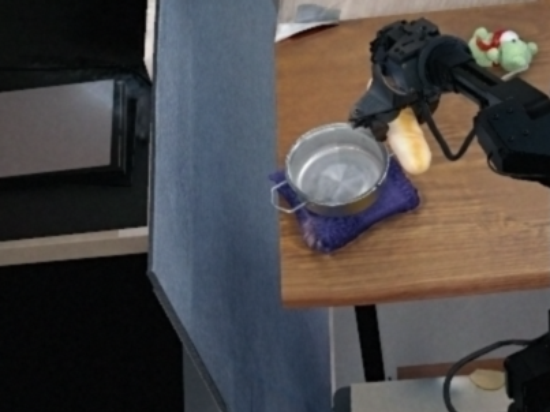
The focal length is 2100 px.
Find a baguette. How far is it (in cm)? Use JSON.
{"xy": [411, 152], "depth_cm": 192.3}
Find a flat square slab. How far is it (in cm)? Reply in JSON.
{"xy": [100, 146], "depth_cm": 206.4}
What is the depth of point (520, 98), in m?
1.571
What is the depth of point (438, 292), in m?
1.962
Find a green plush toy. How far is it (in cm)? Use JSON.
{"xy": [516, 60], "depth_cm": 208.3}
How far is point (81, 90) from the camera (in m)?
2.111
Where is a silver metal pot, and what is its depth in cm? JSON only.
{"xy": [348, 158], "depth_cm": 203.1}
